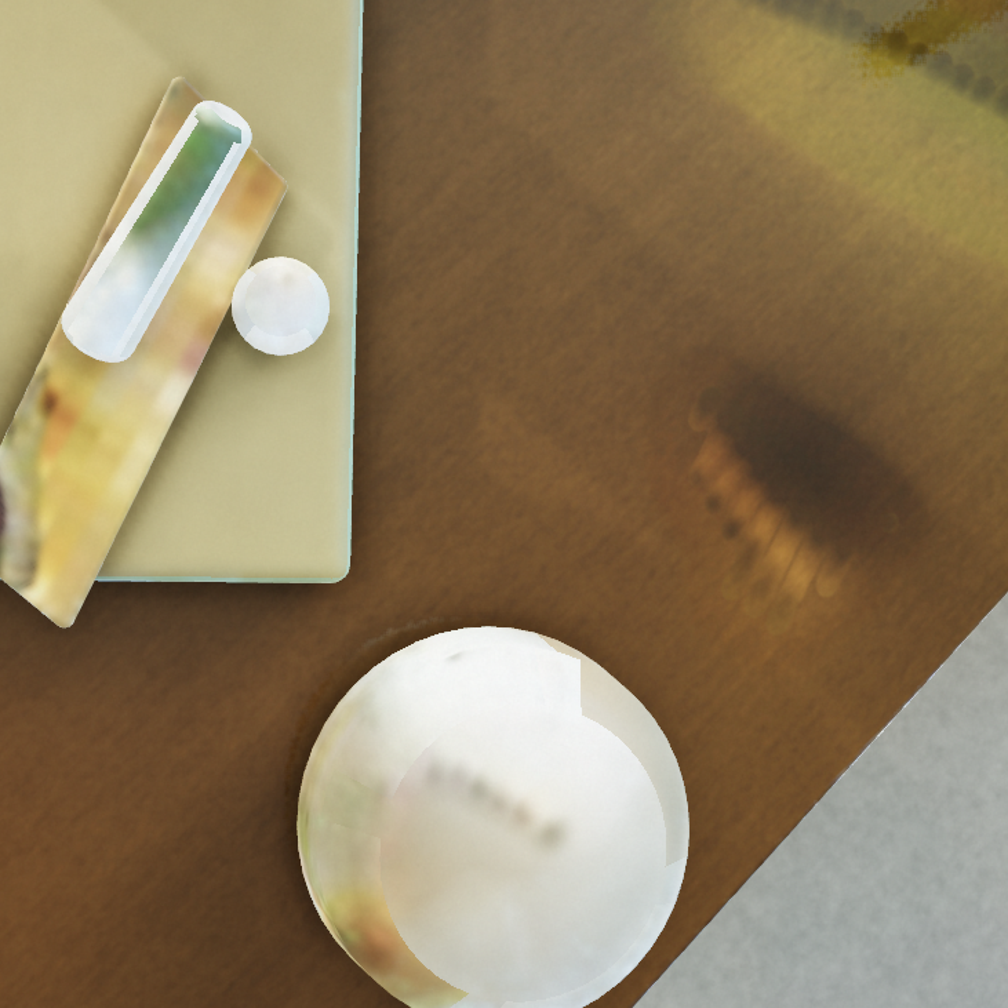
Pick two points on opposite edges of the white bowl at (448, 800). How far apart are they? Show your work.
True size: about 15.5 cm
Edge pixels: (297, 817), (687, 817)
Apparent size = 687 - 297 = 390 px
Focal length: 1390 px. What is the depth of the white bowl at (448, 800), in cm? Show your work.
Depth = focal length * true size / apparent size = 1390 * 15.5 / 390 = 55.2 cm
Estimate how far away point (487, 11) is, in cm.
60.8
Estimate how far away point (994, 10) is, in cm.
64.9
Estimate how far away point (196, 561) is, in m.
0.553
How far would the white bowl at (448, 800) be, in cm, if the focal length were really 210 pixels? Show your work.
Depth = focal length * true size / apparent size = 210 * 15.5 / 390 = 8.3 cm
